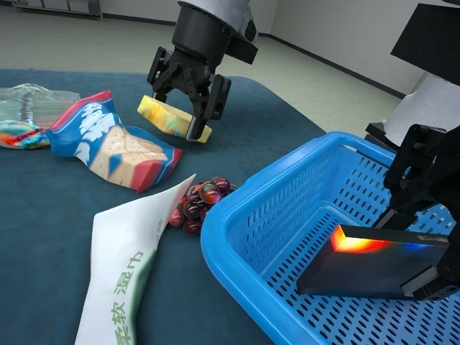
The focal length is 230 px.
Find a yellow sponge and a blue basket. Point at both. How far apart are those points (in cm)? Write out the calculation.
Yellow sponge: at (157, 116), depth ≈ 31.9 cm
Blue basket: at (310, 169), depth ≈ 24.9 cm
Difference across the image ≈ 20.1 cm
Depth difference = 31.9 - 24.9 = 7.0 cm
Distance = √(difference across the image² + depth difference²) = √(20.1² + 7.0²) = 21.3 cm
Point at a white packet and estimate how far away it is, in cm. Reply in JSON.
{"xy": [143, 225], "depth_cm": 22.3}
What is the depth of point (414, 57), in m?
0.121
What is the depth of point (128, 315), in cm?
17.8
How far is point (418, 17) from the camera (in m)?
0.121
